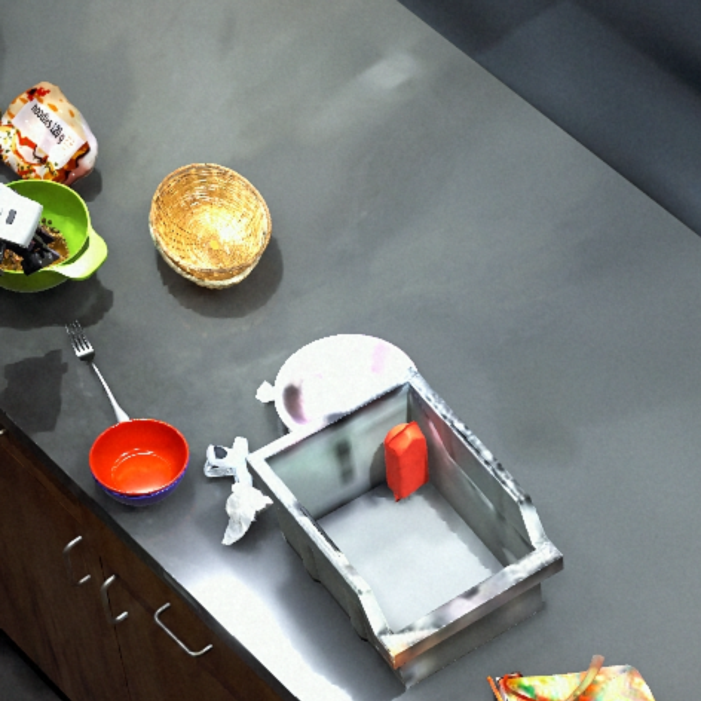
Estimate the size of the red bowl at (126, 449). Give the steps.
Real size ≈ 13.9 cm
Edges: (89, 457), (188, 457)
Apparent size = 188 - 89 = 99 px
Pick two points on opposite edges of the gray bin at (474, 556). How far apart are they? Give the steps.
Real size ≈ 37.9 cm
Edges: (340, 405), (482, 645)
Apparent size = √((482 - 340)² + (645 - 405)²) = 279 px
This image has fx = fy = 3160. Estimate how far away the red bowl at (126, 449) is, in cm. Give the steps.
Depth = focal length · real size / apparent size = 3160 · 13.9 / 99 = 443.7 cm
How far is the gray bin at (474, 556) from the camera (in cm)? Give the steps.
Depth = focal length · real size / apparent size = 3160 · 37.9 / 279 = 429.3 cm
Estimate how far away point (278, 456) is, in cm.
427.1
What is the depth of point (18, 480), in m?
4.752
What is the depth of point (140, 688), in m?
4.845
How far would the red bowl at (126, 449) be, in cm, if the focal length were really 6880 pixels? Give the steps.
Depth = focal length · real size / apparent size = 6880 · 13.9 / 99 = 966.0 cm
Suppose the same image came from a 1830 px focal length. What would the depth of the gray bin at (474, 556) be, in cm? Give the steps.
Depth = focal length · real size / apparent size = 1830 · 37.9 / 279 = 248.6 cm
